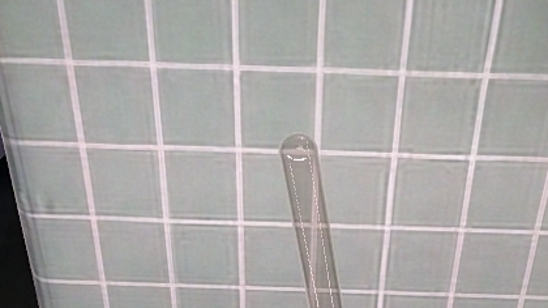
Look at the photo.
- Estimate depth: the glass test tube near (315, 278). Report lengths in centimeters. Round it.
= 49
- Roughly how far is pixel (389, 222) from the glass test tube near (315, 278) in the actual scene? Report lengths in centimeters. Round it.
= 5
- I want to know how far pixel (8, 197) is from the camera. Report lengths in centimeters. Round it.
= 79
- What's the range from the camera to pixel (389, 222)? Report lengths in centimeters. Round it.
= 49
- Of pixel (141, 215) and pixel (441, 48), which sits deeper in the scene?
= pixel (141, 215)
- How far is pixel (491, 99) to pixel (115, 80)? Report lengths in centimeters. Round it.
= 18
- Where along the depth axis is pixel (184, 141), counting from the camera? Report lengths in centimeters. Round it.
= 47
- What's the camera depth reading for pixel (491, 99)? Report lengths in centimeters. Round it.
= 45
